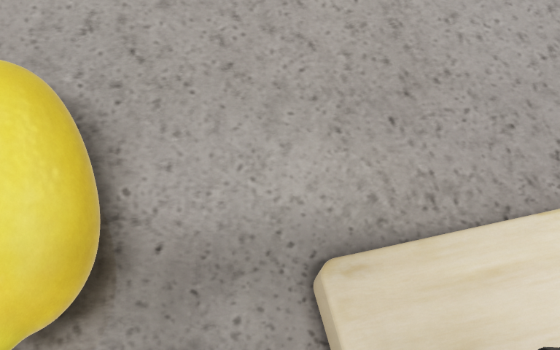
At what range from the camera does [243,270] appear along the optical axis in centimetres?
22.6

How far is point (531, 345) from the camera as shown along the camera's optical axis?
20.7 cm

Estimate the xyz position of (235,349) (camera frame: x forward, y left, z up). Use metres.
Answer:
(0.214, 0.015, -0.057)

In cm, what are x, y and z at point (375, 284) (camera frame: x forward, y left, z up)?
(20.9, -3.0, -3.5)

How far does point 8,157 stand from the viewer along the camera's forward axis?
171 millimetres

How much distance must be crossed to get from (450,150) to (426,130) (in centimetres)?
1.2

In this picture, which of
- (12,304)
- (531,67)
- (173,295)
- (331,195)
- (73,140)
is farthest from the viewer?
(531,67)

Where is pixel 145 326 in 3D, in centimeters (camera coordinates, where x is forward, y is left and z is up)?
(21.3, 4.4, -4.9)

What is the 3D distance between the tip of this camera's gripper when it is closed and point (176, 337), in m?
0.096

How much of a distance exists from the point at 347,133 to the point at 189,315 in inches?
3.64

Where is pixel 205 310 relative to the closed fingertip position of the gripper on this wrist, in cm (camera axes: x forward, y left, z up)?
(9.5, 2.1, -0.8)

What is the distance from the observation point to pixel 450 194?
0.249m

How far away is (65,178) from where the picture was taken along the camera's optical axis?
0.183m

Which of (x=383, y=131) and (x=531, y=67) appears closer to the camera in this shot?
(x=383, y=131)

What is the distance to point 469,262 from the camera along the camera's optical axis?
216 mm

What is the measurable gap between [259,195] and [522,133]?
11.2 cm

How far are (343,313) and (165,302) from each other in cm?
5.9

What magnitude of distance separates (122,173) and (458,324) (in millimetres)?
125

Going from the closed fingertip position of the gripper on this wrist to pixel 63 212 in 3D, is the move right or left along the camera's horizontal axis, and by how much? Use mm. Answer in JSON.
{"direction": "left", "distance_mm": 55}

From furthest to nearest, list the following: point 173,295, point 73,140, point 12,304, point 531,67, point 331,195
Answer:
point 531,67, point 331,195, point 173,295, point 73,140, point 12,304

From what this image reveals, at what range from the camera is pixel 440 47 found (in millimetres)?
280

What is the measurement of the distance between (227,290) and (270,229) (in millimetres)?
27

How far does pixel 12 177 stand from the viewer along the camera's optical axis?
0.556 feet

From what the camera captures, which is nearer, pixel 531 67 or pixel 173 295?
pixel 173 295

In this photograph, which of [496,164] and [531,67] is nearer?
[496,164]

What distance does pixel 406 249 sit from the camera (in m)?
0.215
